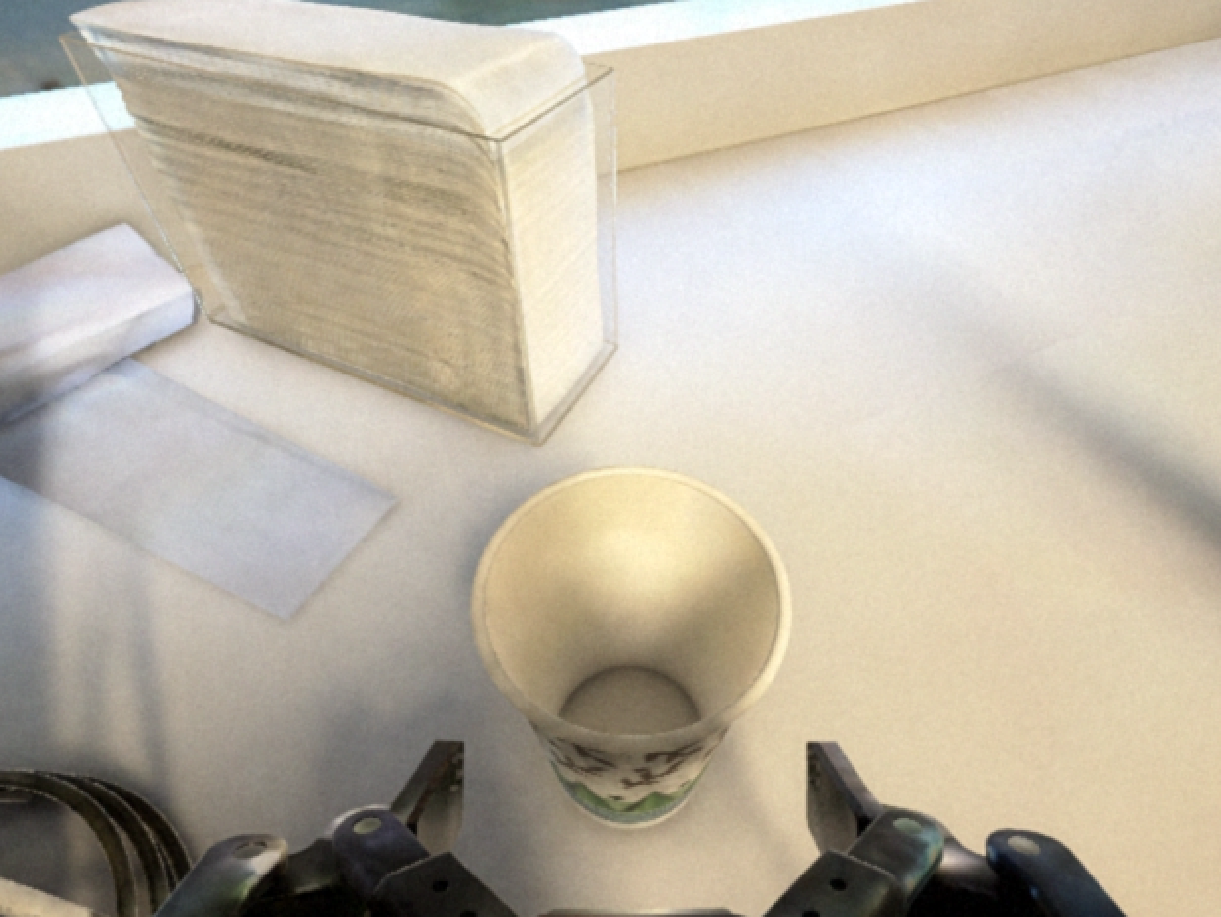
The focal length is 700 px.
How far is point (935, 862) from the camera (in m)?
0.12
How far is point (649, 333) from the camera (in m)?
0.46
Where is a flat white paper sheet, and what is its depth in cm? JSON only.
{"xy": [172, 500], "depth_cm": 35.8}
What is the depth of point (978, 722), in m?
0.28
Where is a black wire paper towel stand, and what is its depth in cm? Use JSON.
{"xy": [64, 916], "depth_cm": 17.6}
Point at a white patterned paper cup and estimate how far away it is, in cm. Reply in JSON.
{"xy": [619, 694], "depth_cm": 28.0}
